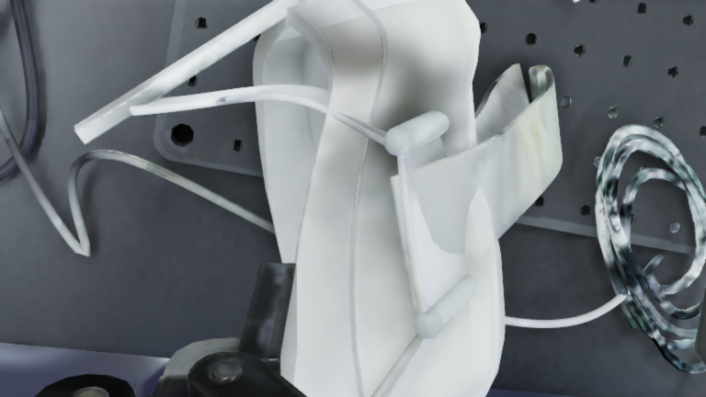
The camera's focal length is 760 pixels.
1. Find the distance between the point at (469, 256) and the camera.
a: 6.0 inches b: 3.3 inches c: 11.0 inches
c
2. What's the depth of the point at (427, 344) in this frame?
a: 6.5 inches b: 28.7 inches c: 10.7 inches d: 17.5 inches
c
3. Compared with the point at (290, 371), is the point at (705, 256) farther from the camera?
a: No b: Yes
b
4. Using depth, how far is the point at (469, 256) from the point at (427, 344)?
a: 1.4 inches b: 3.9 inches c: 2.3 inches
a
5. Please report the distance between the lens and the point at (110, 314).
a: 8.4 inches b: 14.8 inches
b
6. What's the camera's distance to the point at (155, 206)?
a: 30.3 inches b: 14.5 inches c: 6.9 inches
b
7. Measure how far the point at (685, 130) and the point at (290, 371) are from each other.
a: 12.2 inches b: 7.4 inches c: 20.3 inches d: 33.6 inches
a
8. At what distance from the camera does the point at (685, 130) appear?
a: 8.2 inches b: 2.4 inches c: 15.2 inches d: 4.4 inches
c
